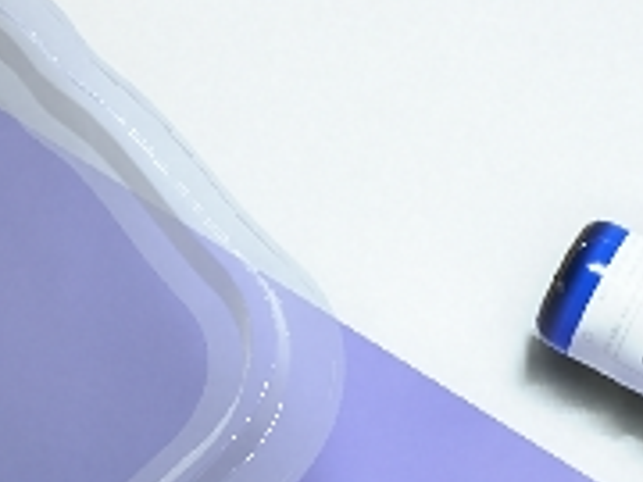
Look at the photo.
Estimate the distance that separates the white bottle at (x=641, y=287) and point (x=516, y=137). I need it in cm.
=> 5.0 cm
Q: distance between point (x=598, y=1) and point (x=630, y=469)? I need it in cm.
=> 9.4 cm
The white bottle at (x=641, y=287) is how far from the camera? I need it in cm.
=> 25.2 cm
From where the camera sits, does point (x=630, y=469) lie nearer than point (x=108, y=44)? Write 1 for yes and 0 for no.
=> 1
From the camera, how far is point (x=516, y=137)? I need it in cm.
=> 29.1 cm
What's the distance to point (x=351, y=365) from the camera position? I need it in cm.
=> 27.2 cm
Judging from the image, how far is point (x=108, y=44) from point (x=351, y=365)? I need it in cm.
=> 8.1 cm
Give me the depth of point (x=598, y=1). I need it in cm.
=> 30.2 cm
